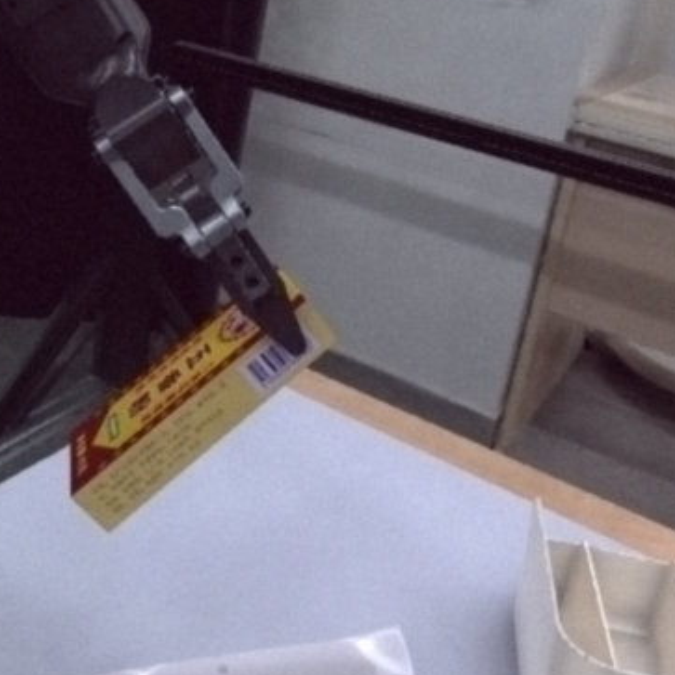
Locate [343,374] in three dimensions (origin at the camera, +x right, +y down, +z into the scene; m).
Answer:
(0.011, 0.076, 1.940)

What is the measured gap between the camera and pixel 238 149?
164.1cm

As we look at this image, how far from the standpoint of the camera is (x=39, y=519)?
0.55 meters

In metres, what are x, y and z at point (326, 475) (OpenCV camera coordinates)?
(-0.008, 0.095, 0.636)

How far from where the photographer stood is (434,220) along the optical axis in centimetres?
170.0

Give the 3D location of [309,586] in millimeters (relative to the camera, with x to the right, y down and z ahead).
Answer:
(-17, 144, 538)

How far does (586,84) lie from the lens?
1501 mm

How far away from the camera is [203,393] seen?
356mm

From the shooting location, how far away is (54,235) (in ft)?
6.33

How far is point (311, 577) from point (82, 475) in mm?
220

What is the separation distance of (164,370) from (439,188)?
4.408 ft

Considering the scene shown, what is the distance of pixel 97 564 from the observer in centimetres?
52.4

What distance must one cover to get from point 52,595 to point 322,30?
1.40 meters

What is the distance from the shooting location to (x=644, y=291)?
5.253 feet

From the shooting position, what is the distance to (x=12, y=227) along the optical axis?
1893 millimetres

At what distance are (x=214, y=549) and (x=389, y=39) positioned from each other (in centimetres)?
128.4

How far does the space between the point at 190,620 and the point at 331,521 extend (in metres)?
0.12
